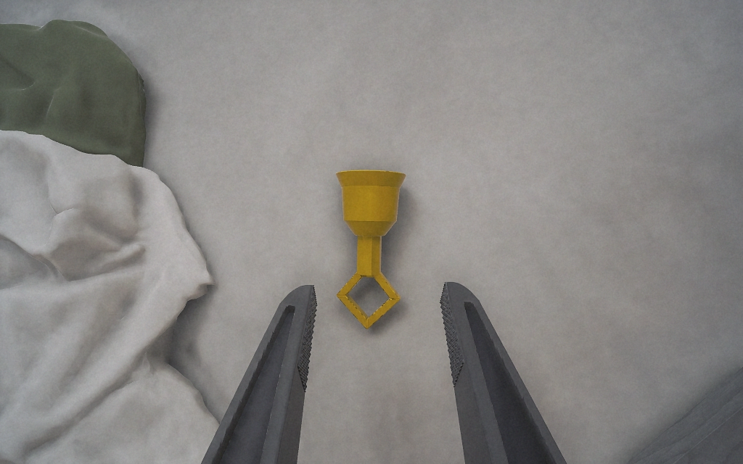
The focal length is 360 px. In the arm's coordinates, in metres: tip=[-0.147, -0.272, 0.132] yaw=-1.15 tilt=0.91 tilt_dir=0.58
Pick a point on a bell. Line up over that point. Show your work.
Bell: at (371, 212)
Spot straight below the gripper: (394, 294)
Offset right in the picture ≈ -0.006 m
Offset up in the picture ≈ 0.030 m
Picture right, in the arm's axes = (cos(yaw), sin(yaw)) = (cos(-1.15), sin(-1.15)) = (0.408, -0.913)
Picture up, in the arm's axes = (-sin(yaw), cos(yaw)) = (0.913, 0.408)
Move = offset right × picture right + offset up × picture up = -0.006 × (0.408, -0.913) + 0.030 × (0.913, 0.408) = (0.025, 0.018) m
Goal = tip + move = (-0.147, -0.272) + (0.025, 0.018) = (-0.122, -0.254) m
Distance to move = √(0.025² + 0.018²) = 0.031 m
Lined up before the move (within 0.02 m)? 0.031 ≥ 0.02, so no
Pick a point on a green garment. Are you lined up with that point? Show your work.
Green garment: at (59, 67)
Spot straight below the gripper: (394, 294)
Offset right in the picture ≈ -0.149 m
Offset up in the picture ≈ 0.101 m
Picture right, in the arm's axes = (cos(yaw), sin(yaw)) = (cos(-1.15), sin(-1.15)) = (0.408, -0.913)
Picture up, in the arm's axes = (-sin(yaw), cos(yaw)) = (0.913, 0.408)
Move = offset right × picture right + offset up × picture up = -0.149 × (0.408, -0.913) + 0.101 × (0.913, 0.408) = (0.031, 0.177) m
Goal = tip + move = (-0.147, -0.272) + (0.031, 0.177) = (-0.116, -0.095) m
Distance to move = √(0.031² + 0.177²) = 0.180 m
Lined up (within 0.02 m)? 0.180 ≥ 0.02, so no
